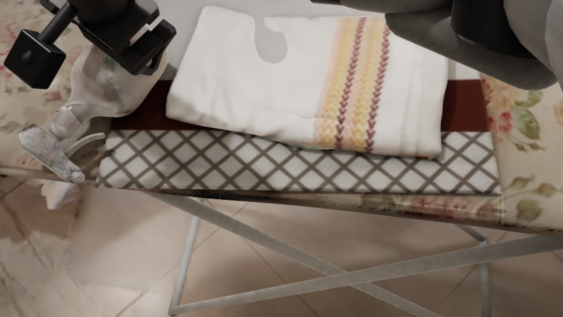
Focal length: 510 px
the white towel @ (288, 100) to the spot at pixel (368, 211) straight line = 16 centimeters
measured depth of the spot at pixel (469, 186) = 57 centimeters
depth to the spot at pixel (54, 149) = 58 centimeters
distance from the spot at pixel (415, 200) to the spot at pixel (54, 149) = 41 centimeters
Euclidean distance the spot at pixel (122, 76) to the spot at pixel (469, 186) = 42 centimeters
